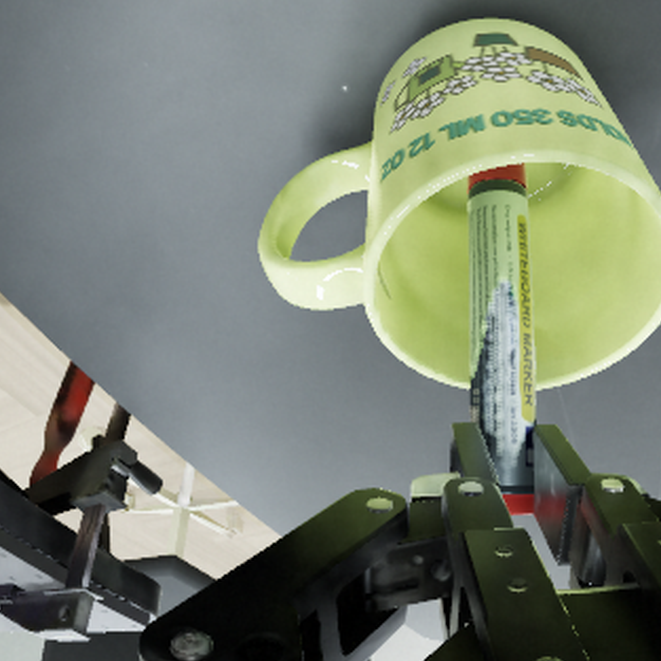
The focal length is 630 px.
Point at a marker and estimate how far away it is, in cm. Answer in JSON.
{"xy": [499, 286], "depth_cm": 16.6}
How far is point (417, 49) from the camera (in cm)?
19.0
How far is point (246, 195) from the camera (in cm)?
24.4
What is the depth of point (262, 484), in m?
0.425
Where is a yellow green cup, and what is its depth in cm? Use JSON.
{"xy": [581, 182], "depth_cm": 22.5}
